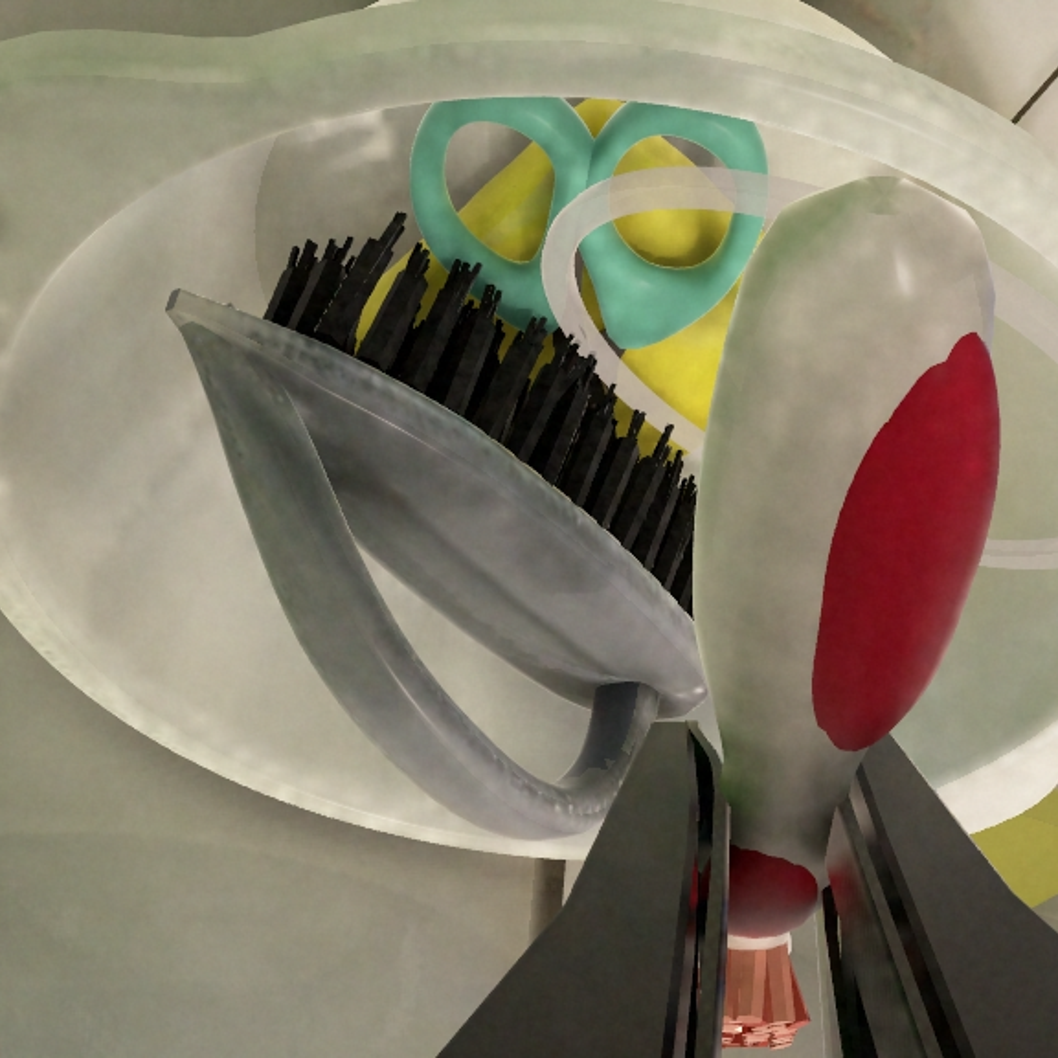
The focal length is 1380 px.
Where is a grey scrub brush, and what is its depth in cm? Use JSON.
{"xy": [392, 447], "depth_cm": 22.9}
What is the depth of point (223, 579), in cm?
28.3
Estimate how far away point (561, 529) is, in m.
0.248
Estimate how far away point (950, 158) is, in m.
0.165
